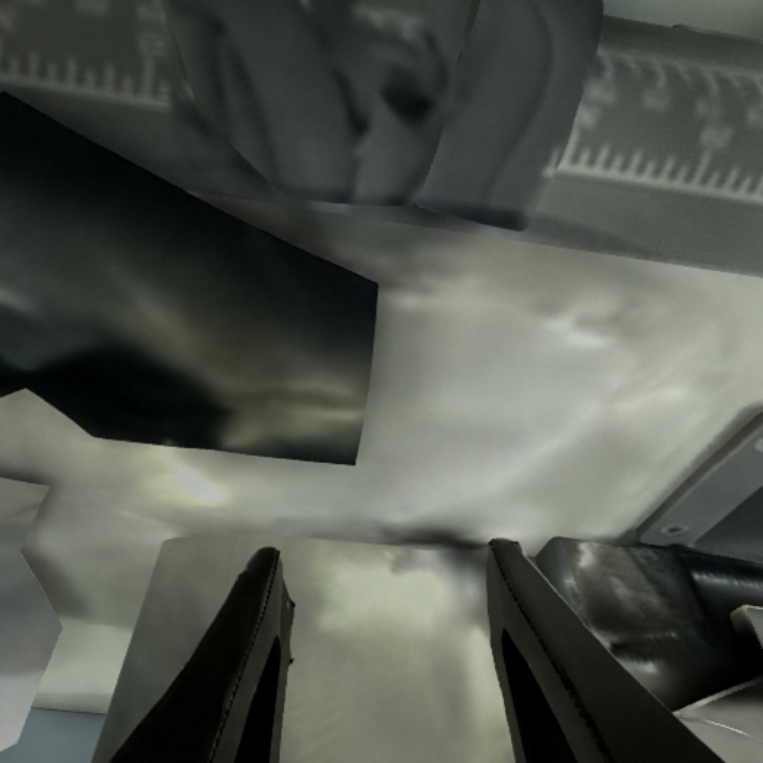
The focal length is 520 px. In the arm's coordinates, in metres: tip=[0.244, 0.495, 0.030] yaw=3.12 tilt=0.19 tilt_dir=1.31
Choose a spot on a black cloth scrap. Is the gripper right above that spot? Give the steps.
Black cloth scrap: at (283, 331)
Where the gripper would land: (380, 392)
Error right in the image ≈ -0.021 m
Error up in the image ≈ 0.027 m
Image right, in the arm's axes = (cos(yaw), sin(yaw)) = (cos(3.12), sin(3.12)) = (-1.000, 0.022)
Image up, in the arm's axes = (-sin(yaw), cos(yaw)) = (-0.022, -1.000)
Move = error right × image right + error up × image up = -0.021 × (-1.000, 0.022) + 0.027 × (-0.022, -1.000) = (0.020, -0.027) m
New position = tip + move = (0.244, 0.495) + (0.020, -0.027) = (0.264, 0.468) m
Distance to move = √(0.020² + (-0.027)²) = 0.034 m
Lined up (within 0.02 m)? 0.034 ≥ 0.02, so no
